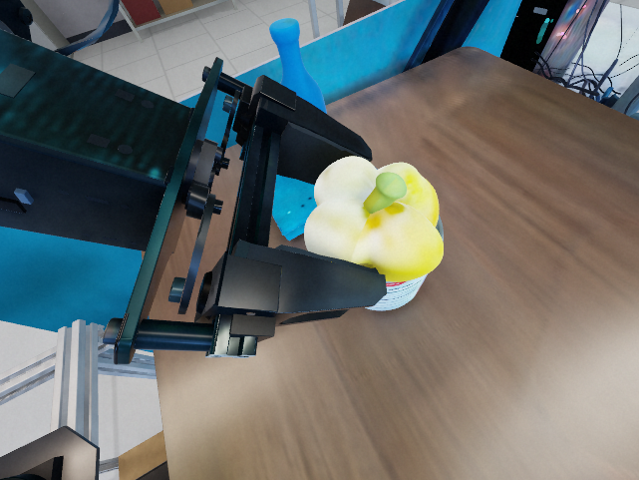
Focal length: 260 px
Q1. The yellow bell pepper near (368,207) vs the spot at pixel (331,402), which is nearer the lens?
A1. the yellow bell pepper near (368,207)

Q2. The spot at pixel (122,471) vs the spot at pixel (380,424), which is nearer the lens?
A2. the spot at pixel (380,424)

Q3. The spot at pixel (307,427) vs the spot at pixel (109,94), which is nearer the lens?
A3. the spot at pixel (109,94)

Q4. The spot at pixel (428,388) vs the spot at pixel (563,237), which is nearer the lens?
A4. the spot at pixel (428,388)

